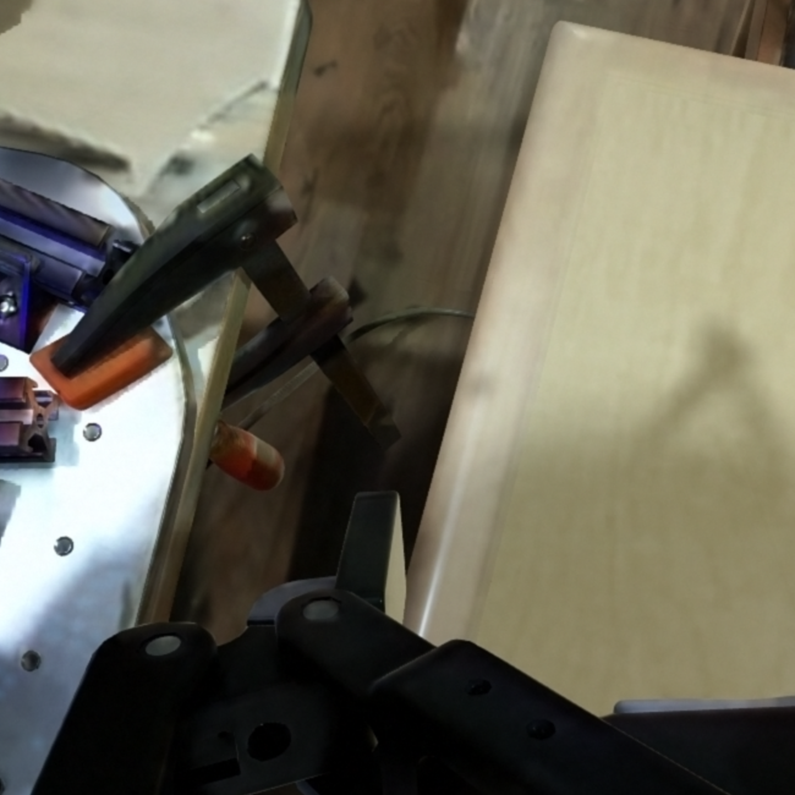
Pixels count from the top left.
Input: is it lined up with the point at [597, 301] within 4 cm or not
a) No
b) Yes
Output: b
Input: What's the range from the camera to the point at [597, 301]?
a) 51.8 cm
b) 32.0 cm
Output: b
